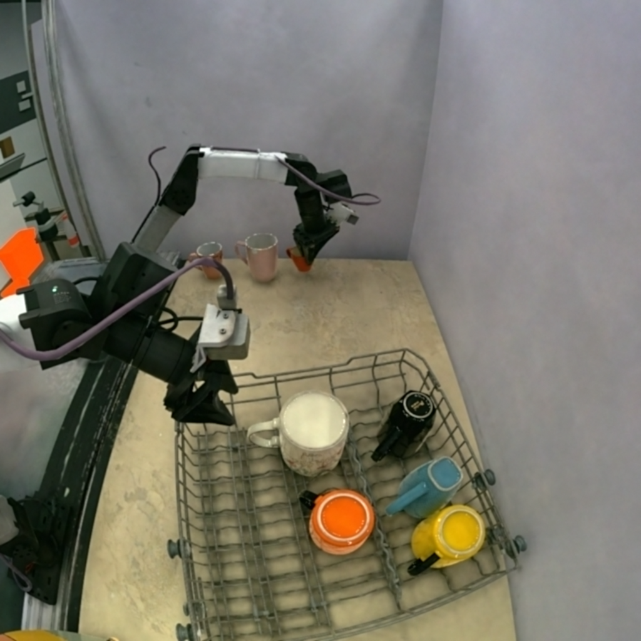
How much distance separates the camera from the grey dish rack seen at (491, 537)? (in cm) Roughly is fine. Leave out the unit.
38
For the black cup seen at (412, 414) and the blue cup seen at (432, 484), whose distance to the camera is larger?
black cup
Pick the nearer of the light pink cup seen at (260, 247) and the orange cup seen at (332, 521).
orange cup
What's the depth of pixel (7, 465) in this frame? (in cm) Roughly is fine. Leave out the unit.
44
please estimate depth for the large white cup seen at (310, 441)
(in cm) Roughly is fine. Leave out the unit.
44
How far from the large white cup seen at (310, 441) is the grey dish rack seen at (491, 537)? (in cm) Roughly is fine. Leave out the unit.
32
Measure the orange cup seen at (332, 521) to the black cup seen at (412, 414), straight line. (in cm) Roughly is fine. Leave out the unit.
19
